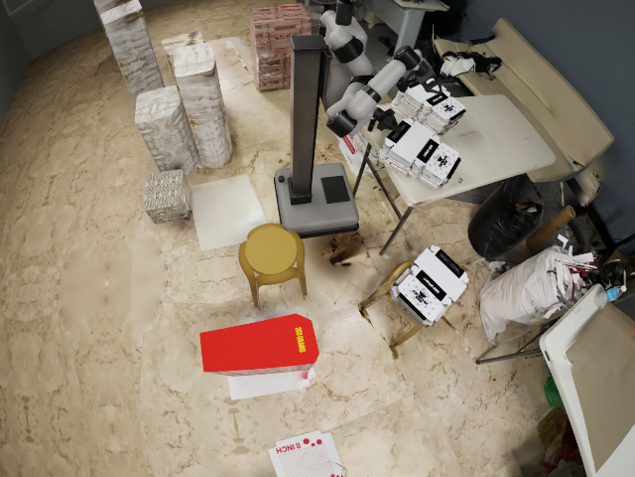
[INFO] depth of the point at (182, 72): 1.49 metres.
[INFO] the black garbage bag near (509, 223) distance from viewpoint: 1.68 metres.
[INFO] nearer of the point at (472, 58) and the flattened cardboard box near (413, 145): The flattened cardboard box near (413, 145).
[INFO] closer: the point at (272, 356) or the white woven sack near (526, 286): The point at (272, 356).
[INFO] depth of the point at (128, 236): 1.93 metres.
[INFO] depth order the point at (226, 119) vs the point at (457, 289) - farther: The point at (226, 119).
